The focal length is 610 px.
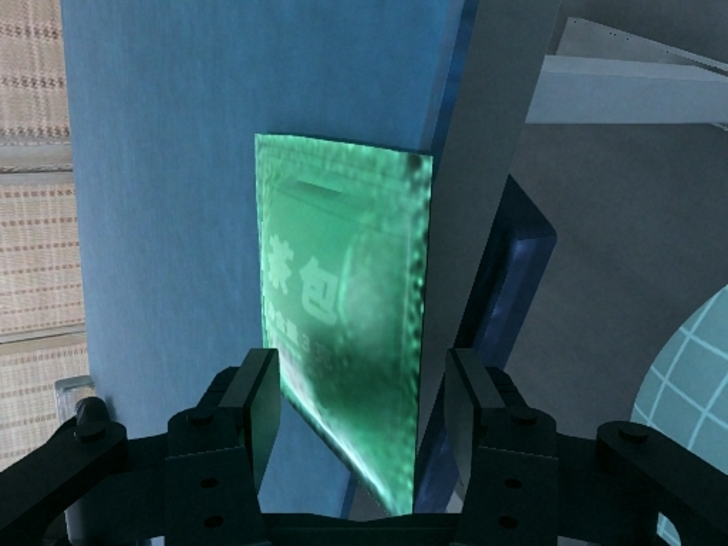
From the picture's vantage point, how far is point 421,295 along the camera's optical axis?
0.420 feet

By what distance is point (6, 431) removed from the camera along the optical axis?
1.180 m

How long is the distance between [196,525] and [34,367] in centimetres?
126.2

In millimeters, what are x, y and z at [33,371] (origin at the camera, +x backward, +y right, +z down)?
(-1170, -637, 190)

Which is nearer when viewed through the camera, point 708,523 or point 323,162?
point 708,523

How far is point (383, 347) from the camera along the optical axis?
13.8 centimetres

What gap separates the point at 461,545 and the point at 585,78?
1.999 ft

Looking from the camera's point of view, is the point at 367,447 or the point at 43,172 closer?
the point at 367,447

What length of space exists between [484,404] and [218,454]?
0.182 feet

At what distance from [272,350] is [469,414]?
0.053 m

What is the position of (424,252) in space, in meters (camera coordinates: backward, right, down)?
(-0.126, 0.013, -0.004)

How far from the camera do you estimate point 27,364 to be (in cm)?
116.2

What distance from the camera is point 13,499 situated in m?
0.090

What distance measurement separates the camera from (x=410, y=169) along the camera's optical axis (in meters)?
0.127

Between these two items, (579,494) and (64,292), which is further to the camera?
(64,292)

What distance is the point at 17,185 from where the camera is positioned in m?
0.801

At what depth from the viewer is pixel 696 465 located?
9.9cm
